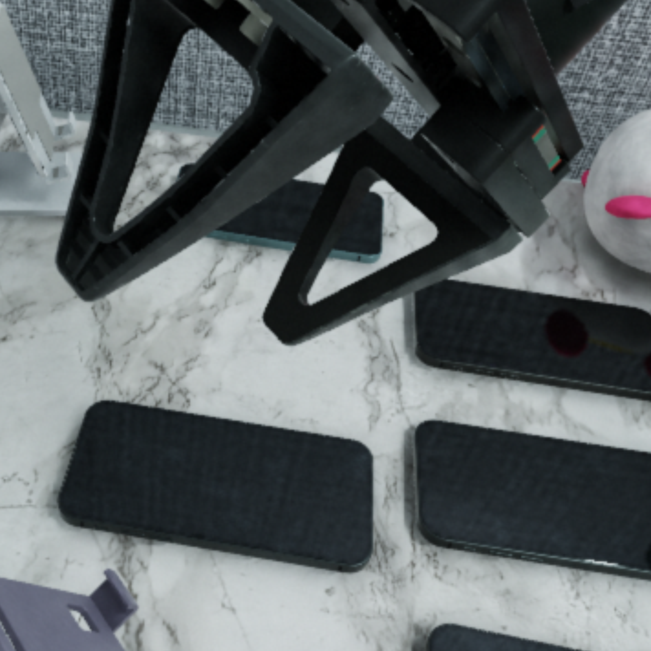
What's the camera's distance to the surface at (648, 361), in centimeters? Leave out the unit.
49.9
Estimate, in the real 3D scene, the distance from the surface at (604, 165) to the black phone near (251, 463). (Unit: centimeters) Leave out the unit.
30.4
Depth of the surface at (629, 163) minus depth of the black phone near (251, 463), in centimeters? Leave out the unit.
12.7
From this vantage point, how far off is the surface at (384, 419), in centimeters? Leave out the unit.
44.7
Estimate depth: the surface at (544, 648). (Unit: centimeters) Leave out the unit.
36.2
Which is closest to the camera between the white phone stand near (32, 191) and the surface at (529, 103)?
surface at (529, 103)
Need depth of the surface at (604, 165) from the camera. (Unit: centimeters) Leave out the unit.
54.4
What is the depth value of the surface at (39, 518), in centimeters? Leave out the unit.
36.9
